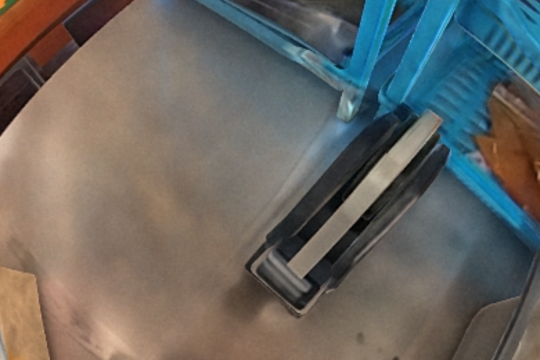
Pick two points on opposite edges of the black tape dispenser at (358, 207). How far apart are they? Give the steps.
Physical size ≈ 5.7 cm
Edges: (322, 175), (387, 233)
Size in pixels = √((387 − 322)² + (233 − 175)²) = 87 px
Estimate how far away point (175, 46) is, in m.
0.333
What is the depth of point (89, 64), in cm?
33.1
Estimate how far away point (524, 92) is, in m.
0.294
